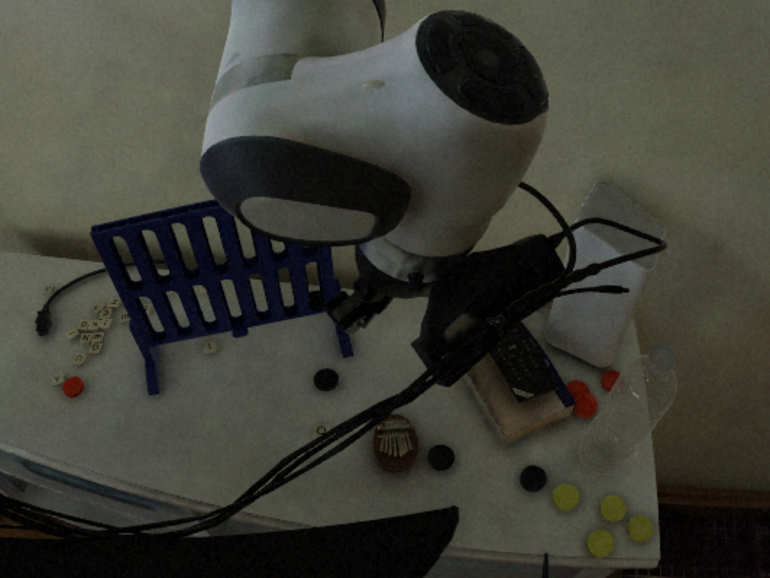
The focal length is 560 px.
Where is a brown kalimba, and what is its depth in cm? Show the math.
Location: (392, 432)
Edges: (372, 444), (418, 444)
Span in the image = 418 - 372 = 46 px
Physical span ≈ 5.3 cm
Depth = focal length × physical span / span in the image = 560 × 5.3 / 46 = 64.5 cm
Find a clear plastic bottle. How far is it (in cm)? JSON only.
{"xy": [650, 394], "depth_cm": 45.0}
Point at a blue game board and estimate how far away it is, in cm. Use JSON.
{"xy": [236, 264], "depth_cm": 63.5}
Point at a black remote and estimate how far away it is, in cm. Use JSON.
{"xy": [511, 359], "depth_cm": 63.4}
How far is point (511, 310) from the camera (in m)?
0.355
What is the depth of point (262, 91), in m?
0.256
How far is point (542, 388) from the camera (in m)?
0.600
